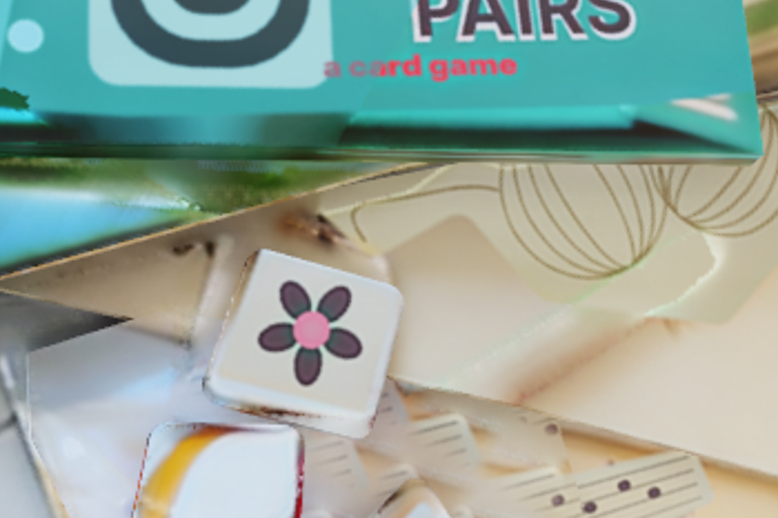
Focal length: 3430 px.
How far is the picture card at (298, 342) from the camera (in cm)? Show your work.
Actual size ~ 3.5 cm
Endpoints: (222, 323), (388, 366)
Size in the image = sqrt((388 - 222)**2 + (366 - 323)**2) = 171 px
Depth = focal length * actual size / size in the image = 3430 * 3.5 / 171 = 70.2 cm
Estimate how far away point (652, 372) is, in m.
0.703
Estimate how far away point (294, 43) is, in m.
0.676
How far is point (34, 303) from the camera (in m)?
0.662
